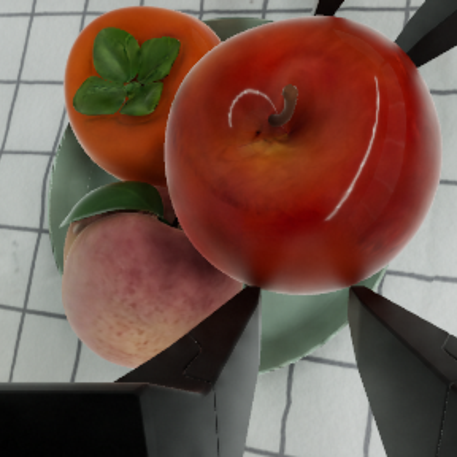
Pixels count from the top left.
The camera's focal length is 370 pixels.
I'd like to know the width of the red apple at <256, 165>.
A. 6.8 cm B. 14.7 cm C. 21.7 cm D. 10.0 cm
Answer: A
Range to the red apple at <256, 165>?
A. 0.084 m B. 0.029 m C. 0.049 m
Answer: A
